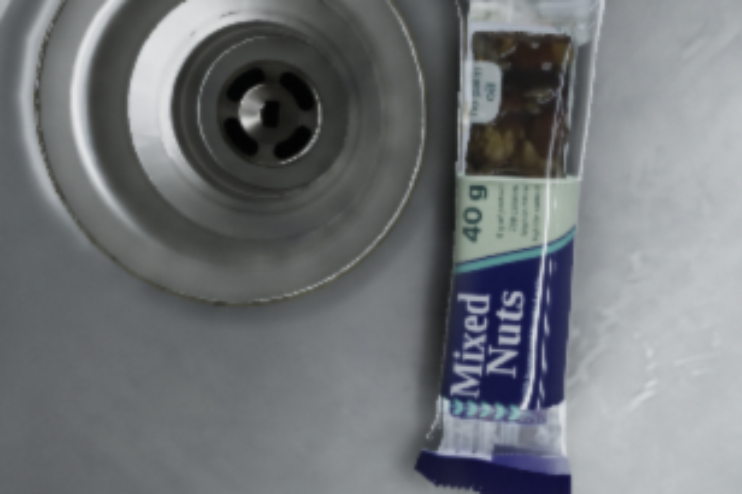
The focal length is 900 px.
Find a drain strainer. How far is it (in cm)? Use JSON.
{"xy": [251, 104], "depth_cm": 31.3}
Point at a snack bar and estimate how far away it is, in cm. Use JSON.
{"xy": [490, 353], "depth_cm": 25.0}
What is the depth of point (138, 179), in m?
0.29
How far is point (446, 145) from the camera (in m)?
0.26
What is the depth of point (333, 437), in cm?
27.2
